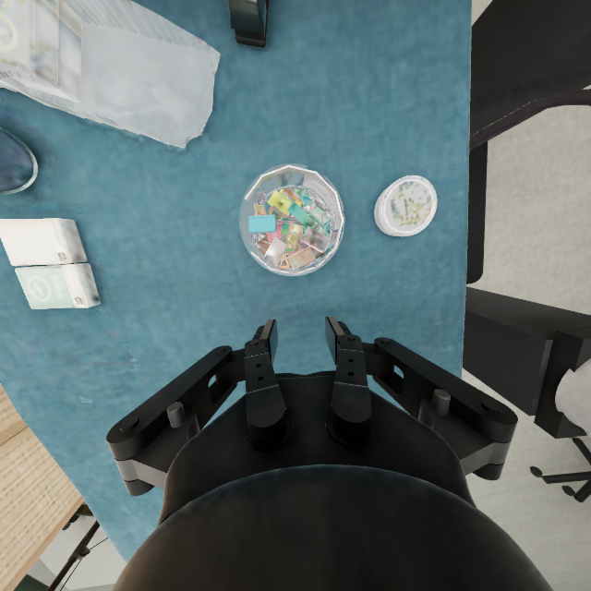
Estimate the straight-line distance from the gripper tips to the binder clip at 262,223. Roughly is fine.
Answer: 11 centimeters
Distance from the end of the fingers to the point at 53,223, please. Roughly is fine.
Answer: 30 centimeters
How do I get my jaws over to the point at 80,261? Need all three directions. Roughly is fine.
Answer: left 27 centimeters / up 5 centimeters / forward 9 centimeters
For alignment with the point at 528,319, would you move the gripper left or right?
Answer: right
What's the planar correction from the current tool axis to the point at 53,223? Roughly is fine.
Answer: left 28 centimeters / up 9 centimeters
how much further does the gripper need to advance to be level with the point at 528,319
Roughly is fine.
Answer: 17 centimeters
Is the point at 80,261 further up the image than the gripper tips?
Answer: yes
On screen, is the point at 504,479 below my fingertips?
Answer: yes
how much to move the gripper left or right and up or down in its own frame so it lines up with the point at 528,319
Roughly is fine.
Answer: right 41 centimeters / down 6 centimeters
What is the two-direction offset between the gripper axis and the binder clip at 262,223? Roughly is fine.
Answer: left 4 centimeters / up 9 centimeters
